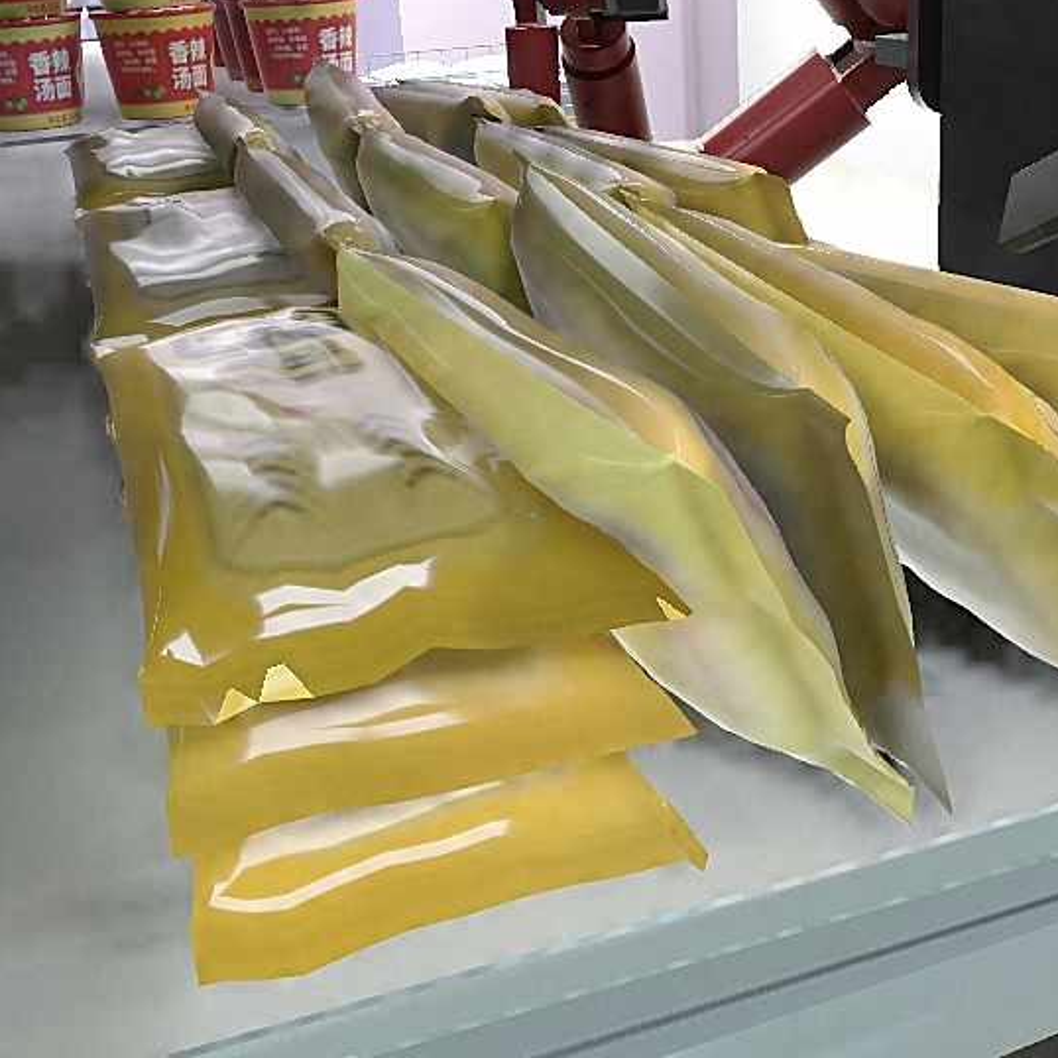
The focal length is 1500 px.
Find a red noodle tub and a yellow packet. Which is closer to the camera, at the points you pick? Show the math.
Red noodle tub: pixel (46, 65), depth ≈ 132.8 cm
Yellow packet: pixel (769, 646), depth ≈ 26.1 cm
Compare the depths: 26.1 < 132.8
Closer: yellow packet
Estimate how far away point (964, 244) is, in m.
1.034
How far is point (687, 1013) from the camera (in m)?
0.258
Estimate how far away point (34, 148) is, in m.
1.241
